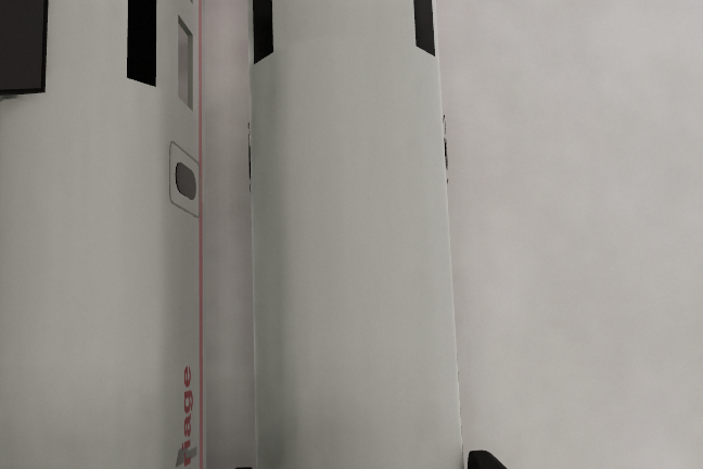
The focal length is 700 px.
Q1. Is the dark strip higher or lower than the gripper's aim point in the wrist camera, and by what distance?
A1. 64 millimeters up

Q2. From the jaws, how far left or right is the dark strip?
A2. 54 millimeters left

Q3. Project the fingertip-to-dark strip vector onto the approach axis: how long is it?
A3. 26 millimeters

